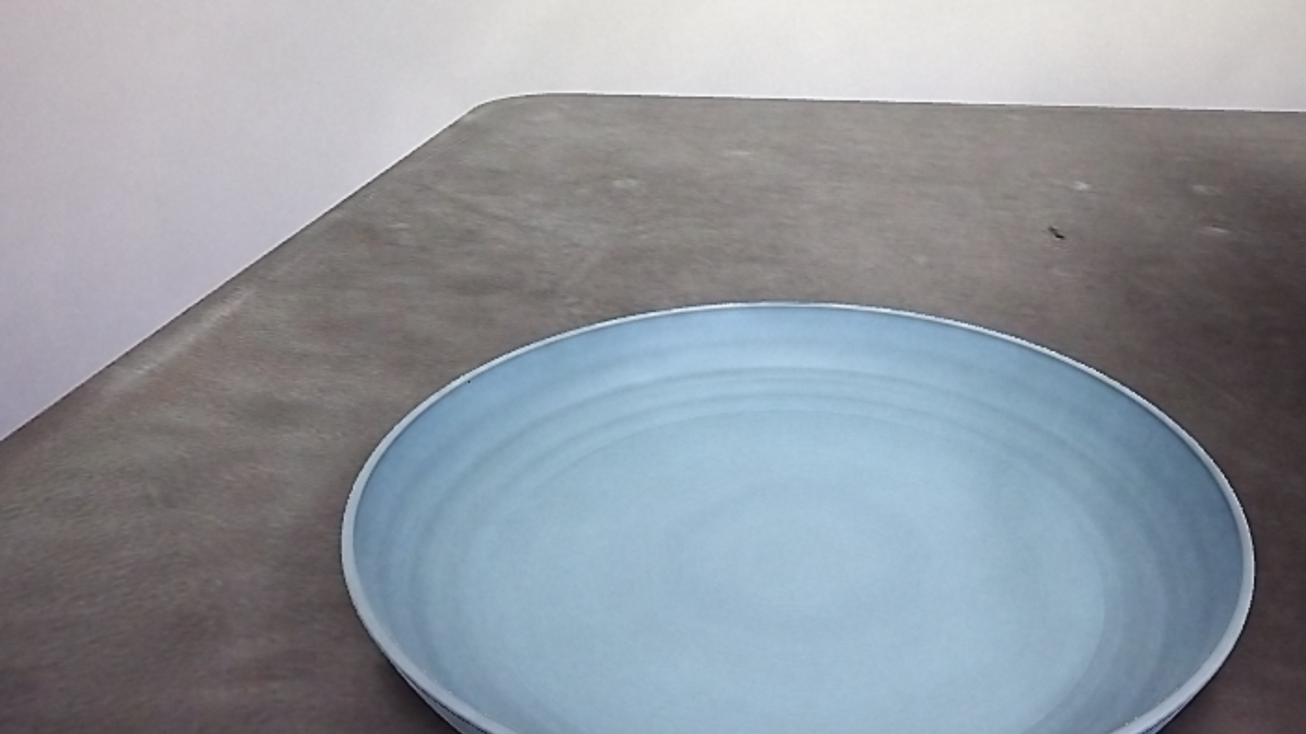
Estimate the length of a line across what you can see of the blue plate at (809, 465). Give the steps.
Real size ≈ 19.1 cm
Edge pixels: (342, 560), (1253, 560)
Size in pixels = 1253 − 342 = 911 px
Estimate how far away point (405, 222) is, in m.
0.511
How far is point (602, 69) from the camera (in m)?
0.778
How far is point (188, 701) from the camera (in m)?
0.225
